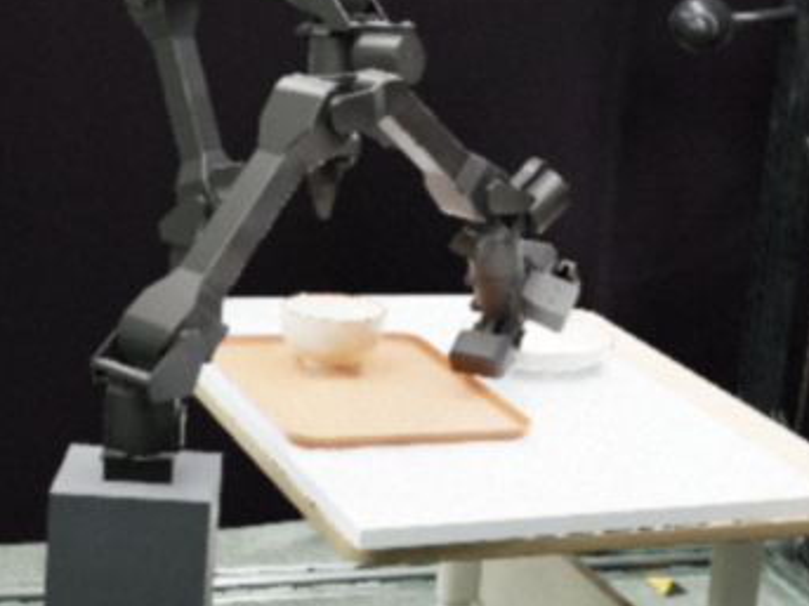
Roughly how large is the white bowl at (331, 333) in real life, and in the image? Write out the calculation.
True span ≈ 11.1 cm
Edge pixels: (281, 331), (384, 331)
Apparent span = 384 − 281 = 103 px
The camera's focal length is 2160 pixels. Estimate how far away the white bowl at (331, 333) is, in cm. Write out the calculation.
Distance = focal length × true span / apparent span = 2160 × 11.1 / 103 = 232.8 cm
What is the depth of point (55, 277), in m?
3.380
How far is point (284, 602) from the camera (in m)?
3.362
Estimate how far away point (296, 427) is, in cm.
213.1
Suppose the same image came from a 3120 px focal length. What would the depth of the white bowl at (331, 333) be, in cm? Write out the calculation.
Distance = focal length × true span / apparent span = 3120 × 11.1 / 103 = 336.2 cm
